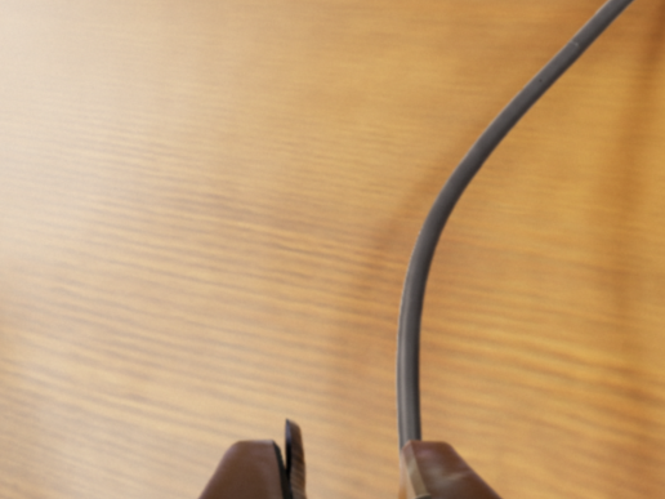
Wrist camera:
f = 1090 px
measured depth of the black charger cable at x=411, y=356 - 176 millimeters.
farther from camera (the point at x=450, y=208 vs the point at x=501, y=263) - The point at x=501, y=263.
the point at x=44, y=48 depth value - 294 millimeters.
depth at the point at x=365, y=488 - 216 millimeters.
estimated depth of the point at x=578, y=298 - 216 millimeters.
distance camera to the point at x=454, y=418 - 215 millimeters.
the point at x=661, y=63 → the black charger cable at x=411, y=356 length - 94 millimeters.
